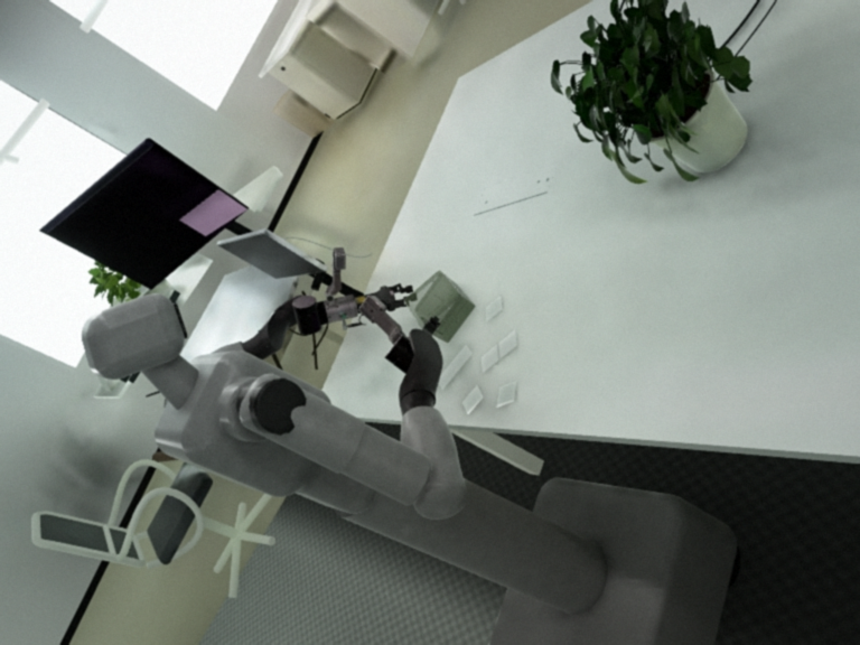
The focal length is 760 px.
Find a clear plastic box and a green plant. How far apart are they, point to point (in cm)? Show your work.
Clear plastic box: pixel (454, 315), depth ≈ 170.2 cm
Green plant: pixel (664, 91), depth ≈ 117.8 cm
Gap in the image plane ≈ 46.1 cm
Depth gap = 170.2 - 117.8 = 52.4 cm
Straight-line distance = √(gap in the image plane² + depth gap²) = √(46.1² + 52.4²) = 69.8 cm
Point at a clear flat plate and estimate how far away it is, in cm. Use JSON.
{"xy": [507, 346], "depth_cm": 154.8}
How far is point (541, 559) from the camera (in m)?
1.598
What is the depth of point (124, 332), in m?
1.200
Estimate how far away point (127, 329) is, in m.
1.201
